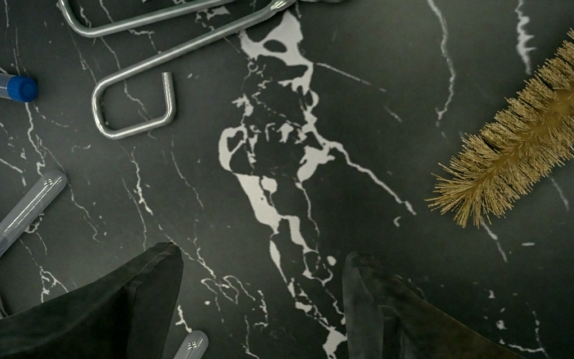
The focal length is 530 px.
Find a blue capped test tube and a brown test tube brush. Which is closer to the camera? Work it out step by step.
Blue capped test tube: at (54, 178), depth ≈ 27.1 cm
Brown test tube brush: at (518, 145), depth ≈ 18.0 cm
Depths: 18.0 < 27.1
Closer: brown test tube brush
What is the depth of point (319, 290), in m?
0.243
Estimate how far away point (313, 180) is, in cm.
23.0
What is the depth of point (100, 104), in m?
0.258
